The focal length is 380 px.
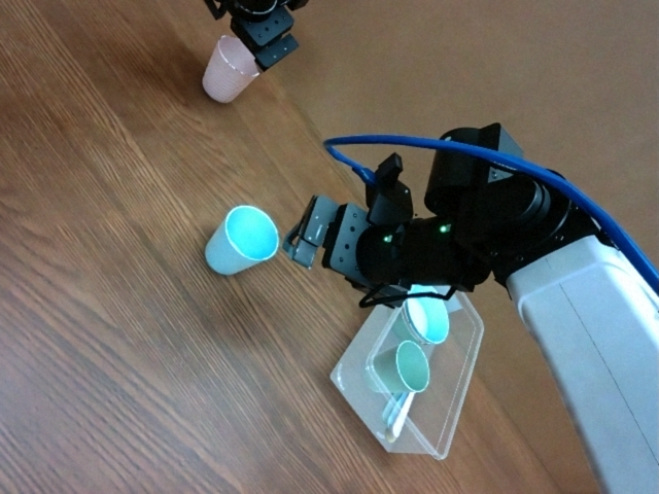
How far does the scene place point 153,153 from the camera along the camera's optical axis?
531mm

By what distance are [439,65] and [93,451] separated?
702 millimetres

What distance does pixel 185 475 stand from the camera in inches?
15.87

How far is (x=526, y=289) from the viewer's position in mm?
202

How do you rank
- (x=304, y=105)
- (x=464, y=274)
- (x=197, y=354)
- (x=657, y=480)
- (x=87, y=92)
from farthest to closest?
1. (x=304, y=105)
2. (x=87, y=92)
3. (x=197, y=354)
4. (x=464, y=274)
5. (x=657, y=480)

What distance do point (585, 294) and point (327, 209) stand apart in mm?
224

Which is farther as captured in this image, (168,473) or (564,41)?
(564,41)

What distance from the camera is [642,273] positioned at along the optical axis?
175mm

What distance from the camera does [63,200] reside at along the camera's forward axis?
1.414 ft

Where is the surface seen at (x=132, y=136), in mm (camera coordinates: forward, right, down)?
(520, -270, -151)

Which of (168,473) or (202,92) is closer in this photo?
(168,473)

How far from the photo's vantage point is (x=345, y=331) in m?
0.636

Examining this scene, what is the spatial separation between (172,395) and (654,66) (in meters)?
0.735

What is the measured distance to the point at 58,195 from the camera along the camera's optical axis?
43.0cm

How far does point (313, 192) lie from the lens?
0.724 meters

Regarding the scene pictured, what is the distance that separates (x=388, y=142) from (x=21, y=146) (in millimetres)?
432

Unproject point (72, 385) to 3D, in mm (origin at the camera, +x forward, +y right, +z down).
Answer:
(371, -250, 135)
